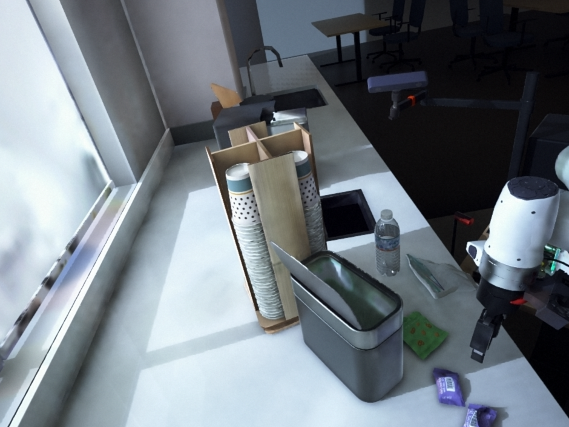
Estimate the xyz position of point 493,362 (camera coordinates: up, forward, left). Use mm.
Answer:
(-314, 810, -441)

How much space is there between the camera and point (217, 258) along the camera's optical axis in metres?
1.26

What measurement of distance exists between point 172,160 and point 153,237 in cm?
71.9

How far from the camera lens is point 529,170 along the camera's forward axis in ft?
4.28

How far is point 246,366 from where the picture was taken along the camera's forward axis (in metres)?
0.90

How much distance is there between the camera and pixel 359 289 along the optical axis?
0.82 metres

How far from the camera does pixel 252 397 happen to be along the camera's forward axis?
83.3cm

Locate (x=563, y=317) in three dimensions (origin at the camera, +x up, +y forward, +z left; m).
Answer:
(-0.160, 0.589, -0.429)

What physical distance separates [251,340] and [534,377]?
2.014 ft

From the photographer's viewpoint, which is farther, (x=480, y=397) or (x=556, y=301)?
(x=480, y=397)

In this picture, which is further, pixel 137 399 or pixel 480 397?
pixel 137 399

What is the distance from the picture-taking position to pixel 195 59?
6.513ft

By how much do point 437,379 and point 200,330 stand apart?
585mm

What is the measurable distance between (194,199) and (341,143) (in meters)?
0.76

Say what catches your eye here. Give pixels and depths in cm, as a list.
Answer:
- clear water bottle [388,248]: 100.2 cm
- bin [343,334]: 71.1 cm
- clear plastic bag [437,285]: 96.5 cm

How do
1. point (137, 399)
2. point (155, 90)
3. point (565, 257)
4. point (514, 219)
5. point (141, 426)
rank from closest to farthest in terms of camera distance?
point (514, 219)
point (141, 426)
point (137, 399)
point (565, 257)
point (155, 90)

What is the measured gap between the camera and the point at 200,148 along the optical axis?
83.10 inches

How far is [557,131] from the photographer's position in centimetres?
125.5
